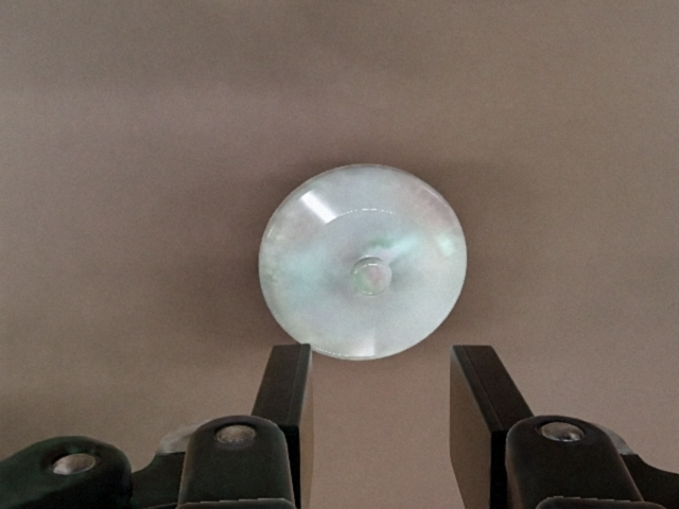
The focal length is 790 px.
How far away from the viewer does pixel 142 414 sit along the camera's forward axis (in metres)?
0.237

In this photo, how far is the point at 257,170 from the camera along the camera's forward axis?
8.65 inches

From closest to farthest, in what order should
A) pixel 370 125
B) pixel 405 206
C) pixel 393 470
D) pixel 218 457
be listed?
pixel 218 457, pixel 405 206, pixel 370 125, pixel 393 470

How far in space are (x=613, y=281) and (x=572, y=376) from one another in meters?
0.032

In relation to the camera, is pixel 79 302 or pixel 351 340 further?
pixel 79 302

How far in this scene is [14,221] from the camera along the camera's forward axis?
222 mm

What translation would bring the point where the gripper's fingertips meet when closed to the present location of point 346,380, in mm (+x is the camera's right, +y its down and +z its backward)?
(-5, 11, -96)

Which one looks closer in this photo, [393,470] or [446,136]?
[446,136]

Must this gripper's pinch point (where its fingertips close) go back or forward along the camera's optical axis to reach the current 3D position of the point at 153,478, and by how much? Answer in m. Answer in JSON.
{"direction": "back", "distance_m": 0.045}

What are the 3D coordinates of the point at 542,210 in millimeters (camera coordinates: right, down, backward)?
(58, -13, -224)

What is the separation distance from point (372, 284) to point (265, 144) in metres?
0.056

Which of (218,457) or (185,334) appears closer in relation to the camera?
(218,457)

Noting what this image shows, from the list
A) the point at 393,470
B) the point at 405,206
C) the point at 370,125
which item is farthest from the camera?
the point at 393,470

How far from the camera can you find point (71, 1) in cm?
20.8

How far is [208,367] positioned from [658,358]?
0.135 meters

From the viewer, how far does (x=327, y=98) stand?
21.5 centimetres

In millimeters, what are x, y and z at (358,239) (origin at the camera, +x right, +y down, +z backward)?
(5, -4, -191)

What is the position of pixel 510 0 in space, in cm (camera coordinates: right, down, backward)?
(4.6, -6.8, -21.0)

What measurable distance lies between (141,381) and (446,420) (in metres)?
0.093

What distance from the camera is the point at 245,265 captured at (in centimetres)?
22.6

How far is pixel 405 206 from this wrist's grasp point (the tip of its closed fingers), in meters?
0.065

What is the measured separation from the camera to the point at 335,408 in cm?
23.8

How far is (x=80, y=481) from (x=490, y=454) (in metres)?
0.051

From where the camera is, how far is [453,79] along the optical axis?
0.215m

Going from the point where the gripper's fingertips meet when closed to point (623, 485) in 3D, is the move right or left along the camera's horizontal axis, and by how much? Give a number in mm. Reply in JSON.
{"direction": "right", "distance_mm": 21}

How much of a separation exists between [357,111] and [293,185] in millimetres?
27

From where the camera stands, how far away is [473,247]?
0.743ft
